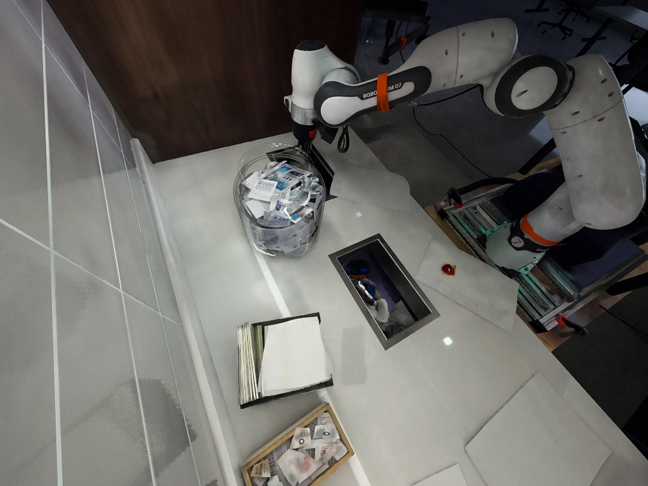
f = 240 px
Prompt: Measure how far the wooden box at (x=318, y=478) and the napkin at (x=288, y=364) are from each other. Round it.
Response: About 19 cm.

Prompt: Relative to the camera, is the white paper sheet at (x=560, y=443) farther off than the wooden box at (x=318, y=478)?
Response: Yes.

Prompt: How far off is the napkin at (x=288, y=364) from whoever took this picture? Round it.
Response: About 46 cm.

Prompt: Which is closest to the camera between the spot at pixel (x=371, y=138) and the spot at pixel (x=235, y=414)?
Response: The spot at pixel (x=235, y=414).

